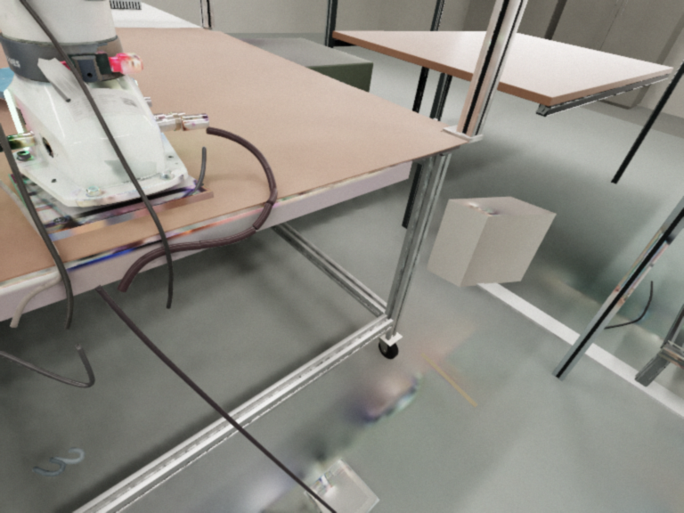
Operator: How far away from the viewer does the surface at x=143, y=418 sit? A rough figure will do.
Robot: 3 ft
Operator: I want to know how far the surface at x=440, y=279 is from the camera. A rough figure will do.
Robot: 5 ft
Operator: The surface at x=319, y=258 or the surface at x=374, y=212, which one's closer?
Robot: The surface at x=319, y=258
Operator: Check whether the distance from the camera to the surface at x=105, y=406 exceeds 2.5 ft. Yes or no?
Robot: Yes
